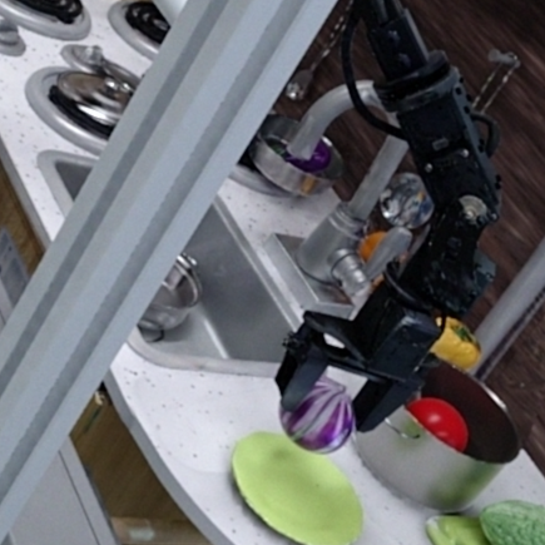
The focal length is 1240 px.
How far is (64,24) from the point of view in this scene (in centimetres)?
119.2

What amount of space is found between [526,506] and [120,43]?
648 millimetres

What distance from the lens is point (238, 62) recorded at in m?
0.384

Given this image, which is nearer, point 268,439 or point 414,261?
point 414,261

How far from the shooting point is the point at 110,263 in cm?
41.9

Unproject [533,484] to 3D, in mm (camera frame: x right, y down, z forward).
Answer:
(205, 166, 977)

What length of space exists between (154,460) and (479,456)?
0.279 m

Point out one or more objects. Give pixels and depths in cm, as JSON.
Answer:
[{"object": "light green plate", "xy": [305, 494], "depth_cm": 80.8}, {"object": "silver pot lid", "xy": [104, 95], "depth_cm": 105.7}, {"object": "faucet spout", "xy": [301, 138], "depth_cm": 94.1}, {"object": "silver utensil", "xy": [298, 85], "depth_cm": 128.3}, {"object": "silver faucet", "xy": [318, 282], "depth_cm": 102.3}]

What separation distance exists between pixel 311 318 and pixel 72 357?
296 mm

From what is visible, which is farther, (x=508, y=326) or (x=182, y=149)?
(x=508, y=326)

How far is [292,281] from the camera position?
3.353 feet

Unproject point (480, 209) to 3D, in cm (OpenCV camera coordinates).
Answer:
(11.6, -3.5, 69.2)

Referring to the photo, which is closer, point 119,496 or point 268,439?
point 268,439

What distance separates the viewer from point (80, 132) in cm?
102.6

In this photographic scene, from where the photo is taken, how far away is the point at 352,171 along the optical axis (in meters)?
1.212

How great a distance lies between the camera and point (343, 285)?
39.31 inches

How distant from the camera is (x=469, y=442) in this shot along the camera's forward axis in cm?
94.1

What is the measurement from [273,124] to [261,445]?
0.445m
